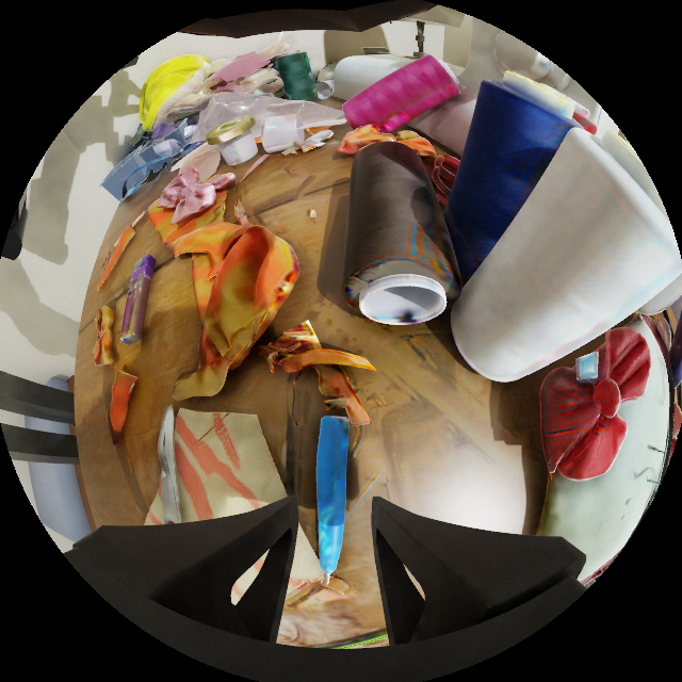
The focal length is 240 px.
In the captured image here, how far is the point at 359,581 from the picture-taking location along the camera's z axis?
0.272 feet

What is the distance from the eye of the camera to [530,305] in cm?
5.7

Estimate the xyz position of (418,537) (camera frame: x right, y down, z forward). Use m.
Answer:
(0.015, 0.038, 0.034)

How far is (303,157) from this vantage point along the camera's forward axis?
19.2 centimetres

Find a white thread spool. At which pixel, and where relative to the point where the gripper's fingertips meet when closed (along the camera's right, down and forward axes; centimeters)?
[572,271], offset (5.9, -8.4, -4.2)

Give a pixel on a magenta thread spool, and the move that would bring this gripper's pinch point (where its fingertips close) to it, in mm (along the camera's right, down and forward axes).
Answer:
(403,99), offset (56, -276, 49)

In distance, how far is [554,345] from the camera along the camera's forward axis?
0.190 feet

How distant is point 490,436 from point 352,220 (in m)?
0.13

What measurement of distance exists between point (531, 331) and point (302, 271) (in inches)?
4.92

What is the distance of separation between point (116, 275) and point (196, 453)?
22.6cm

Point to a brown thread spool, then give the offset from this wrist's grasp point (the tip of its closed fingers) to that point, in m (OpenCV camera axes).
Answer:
[383,230], offset (0.018, -0.109, 0.004)

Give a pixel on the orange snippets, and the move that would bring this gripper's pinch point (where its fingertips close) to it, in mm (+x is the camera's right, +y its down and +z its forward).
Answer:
[294, 341], offset (-22, -67, 47)

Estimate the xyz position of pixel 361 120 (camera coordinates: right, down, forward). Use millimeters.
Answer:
(19, -204, 157)

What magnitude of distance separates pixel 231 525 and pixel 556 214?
103mm

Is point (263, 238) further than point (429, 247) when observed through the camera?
Yes

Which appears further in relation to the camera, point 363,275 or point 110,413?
point 110,413

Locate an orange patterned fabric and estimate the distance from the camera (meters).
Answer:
[245,264], 0.124 meters

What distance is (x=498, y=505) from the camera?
3.46 inches

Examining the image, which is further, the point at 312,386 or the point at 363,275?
the point at 312,386

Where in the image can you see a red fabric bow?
[563, 396]

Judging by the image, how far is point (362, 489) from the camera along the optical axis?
101 millimetres

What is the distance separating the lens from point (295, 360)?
0.12 metres

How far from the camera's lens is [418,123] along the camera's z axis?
180 mm
